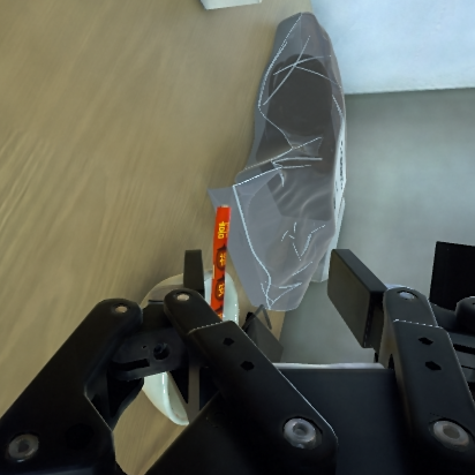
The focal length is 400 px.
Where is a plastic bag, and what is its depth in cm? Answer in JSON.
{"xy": [303, 220], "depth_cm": 50.7}
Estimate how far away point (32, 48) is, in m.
0.241
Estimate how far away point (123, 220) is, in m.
0.329
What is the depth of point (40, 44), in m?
0.245
